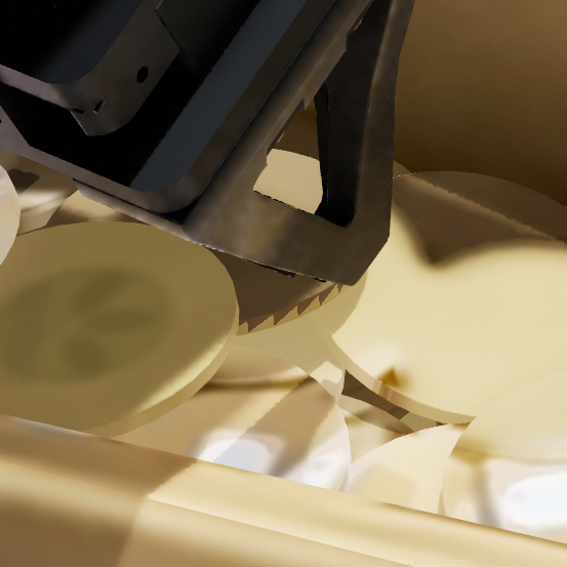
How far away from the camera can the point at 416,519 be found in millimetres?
567

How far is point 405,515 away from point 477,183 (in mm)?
119

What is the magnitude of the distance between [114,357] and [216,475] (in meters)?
0.06

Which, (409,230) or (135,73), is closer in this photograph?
(135,73)

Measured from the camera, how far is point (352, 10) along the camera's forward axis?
0.57 m

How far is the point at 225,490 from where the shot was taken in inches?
22.45

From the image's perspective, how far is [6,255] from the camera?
2.138 feet

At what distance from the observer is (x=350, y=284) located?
63.0 centimetres

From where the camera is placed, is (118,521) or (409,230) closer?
(118,521)

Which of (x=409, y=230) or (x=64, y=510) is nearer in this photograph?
(x=64, y=510)

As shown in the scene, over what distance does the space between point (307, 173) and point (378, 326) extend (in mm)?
35

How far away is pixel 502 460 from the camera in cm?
62.6

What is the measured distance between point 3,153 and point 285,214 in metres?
0.10

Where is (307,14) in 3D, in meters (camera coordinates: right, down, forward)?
(0.003, -0.037, 0.560)

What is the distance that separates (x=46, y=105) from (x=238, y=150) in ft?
0.09

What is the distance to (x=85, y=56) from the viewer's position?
1.771 feet

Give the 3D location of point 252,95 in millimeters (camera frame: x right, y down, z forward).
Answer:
(-4, -26, 556)

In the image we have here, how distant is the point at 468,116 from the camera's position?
692 mm

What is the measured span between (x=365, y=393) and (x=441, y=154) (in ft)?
0.17

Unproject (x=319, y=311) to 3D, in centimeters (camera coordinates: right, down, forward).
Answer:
(0.6, 0.4, 64.9)

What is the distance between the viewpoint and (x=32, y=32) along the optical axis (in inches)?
21.47
